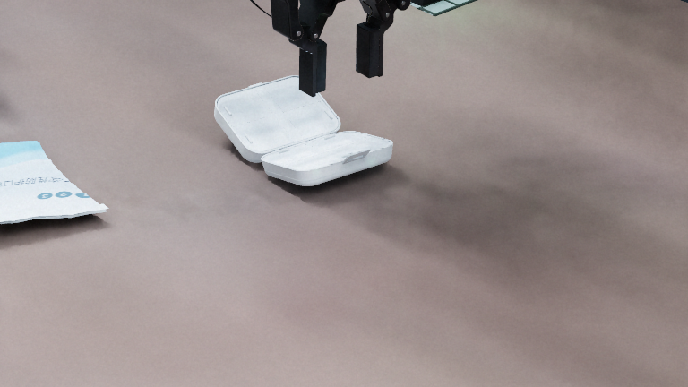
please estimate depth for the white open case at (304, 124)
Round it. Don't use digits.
one hundred seventy-three centimetres
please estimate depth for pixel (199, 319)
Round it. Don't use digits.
one hundred forty-six centimetres
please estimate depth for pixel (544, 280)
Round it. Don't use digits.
one hundred fifty-four centimetres
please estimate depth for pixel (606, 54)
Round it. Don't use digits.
one hundred ninety-six centimetres
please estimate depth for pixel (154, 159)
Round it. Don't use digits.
one hundred seventy-one centimetres
